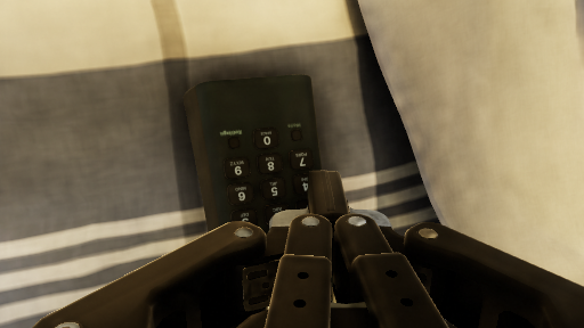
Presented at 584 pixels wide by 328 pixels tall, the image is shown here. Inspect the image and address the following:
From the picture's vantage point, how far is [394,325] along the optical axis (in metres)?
0.081

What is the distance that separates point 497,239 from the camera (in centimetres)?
16.5

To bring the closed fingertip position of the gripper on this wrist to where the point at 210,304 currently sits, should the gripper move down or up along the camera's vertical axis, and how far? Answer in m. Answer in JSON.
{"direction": "down", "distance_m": 0.027}

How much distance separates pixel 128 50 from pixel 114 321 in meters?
0.112

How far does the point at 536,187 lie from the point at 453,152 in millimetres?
31

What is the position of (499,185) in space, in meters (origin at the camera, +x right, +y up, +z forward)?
(0.073, -0.007, 0.159)

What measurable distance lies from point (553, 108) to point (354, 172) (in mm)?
77

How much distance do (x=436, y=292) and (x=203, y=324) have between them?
62mm

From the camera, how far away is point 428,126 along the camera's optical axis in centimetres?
16.9

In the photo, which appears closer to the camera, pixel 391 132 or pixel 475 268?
pixel 475 268

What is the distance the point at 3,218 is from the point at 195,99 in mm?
81

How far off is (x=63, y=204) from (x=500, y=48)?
166 mm

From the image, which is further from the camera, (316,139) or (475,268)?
(316,139)

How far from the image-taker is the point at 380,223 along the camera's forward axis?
0.133m

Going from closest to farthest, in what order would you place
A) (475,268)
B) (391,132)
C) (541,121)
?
(475,268) → (541,121) → (391,132)

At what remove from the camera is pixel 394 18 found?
170 mm

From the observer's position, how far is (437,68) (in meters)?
0.161

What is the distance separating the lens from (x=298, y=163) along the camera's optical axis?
172 mm

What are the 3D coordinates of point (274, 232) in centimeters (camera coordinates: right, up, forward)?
(-0.5, -2.0, 12.9)

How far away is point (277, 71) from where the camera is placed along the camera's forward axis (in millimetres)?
187

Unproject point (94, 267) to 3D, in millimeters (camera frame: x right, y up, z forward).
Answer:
(-74, -39, 169)

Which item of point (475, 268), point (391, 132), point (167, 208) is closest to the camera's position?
point (475, 268)

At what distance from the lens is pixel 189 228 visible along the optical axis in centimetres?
17.7

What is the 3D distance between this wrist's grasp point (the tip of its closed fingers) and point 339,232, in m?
0.050

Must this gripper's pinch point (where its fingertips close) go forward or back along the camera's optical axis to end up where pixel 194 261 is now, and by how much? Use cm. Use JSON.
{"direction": "back", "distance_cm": 6.4}

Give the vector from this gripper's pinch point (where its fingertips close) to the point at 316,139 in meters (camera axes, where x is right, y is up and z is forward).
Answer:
(-0.002, 0.020, 0.009)

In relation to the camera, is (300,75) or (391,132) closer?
(300,75)
